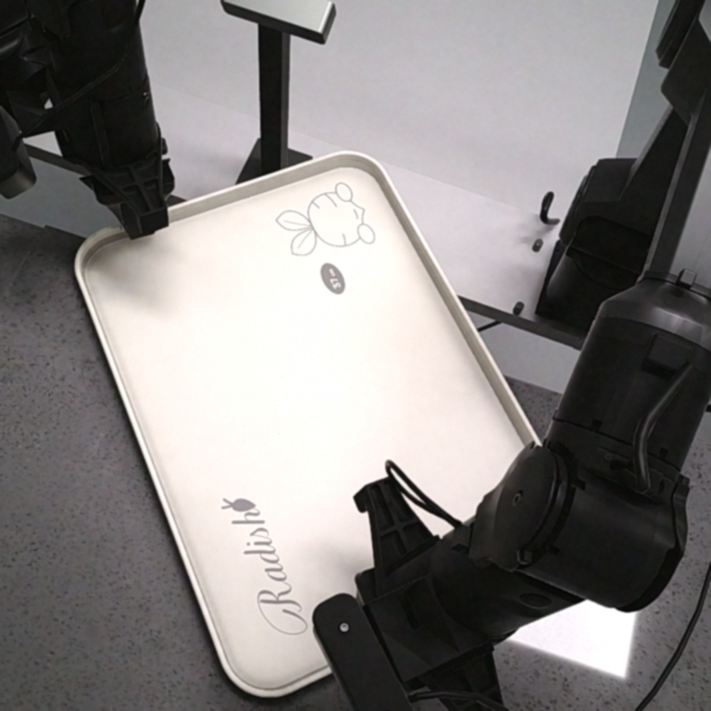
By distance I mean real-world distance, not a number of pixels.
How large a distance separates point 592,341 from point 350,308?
321 mm

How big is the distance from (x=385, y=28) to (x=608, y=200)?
0.408 meters

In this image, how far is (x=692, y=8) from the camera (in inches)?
15.41

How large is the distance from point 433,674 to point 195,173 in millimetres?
541

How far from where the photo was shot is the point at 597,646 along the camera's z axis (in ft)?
1.897

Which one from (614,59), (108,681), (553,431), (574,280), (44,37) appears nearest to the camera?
(553,431)

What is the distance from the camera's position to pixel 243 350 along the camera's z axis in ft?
2.135

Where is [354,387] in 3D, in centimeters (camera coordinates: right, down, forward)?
(-0.1, 2.4, 64.4)

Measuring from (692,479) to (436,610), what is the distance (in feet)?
0.972

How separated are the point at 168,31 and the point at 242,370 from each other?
448 mm

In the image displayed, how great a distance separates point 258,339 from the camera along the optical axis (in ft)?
2.151

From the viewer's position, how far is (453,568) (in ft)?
1.346

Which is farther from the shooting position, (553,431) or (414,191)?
(414,191)

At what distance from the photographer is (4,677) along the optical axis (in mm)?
545

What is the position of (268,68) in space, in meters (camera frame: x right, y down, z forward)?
(-0.069, -0.230, 0.696)

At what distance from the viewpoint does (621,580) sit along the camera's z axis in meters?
0.348

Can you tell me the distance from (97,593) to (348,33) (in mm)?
632

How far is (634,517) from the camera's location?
0.347m

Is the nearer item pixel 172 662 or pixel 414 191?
pixel 172 662

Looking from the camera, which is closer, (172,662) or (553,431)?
(553,431)

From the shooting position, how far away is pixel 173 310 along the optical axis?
26.02 inches

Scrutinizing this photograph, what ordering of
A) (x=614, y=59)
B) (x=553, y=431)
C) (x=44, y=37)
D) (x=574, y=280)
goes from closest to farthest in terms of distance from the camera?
(x=553, y=431) < (x=44, y=37) < (x=574, y=280) < (x=614, y=59)

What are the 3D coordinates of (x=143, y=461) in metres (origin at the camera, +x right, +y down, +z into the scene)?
(-0.149, 0.075, 0.611)
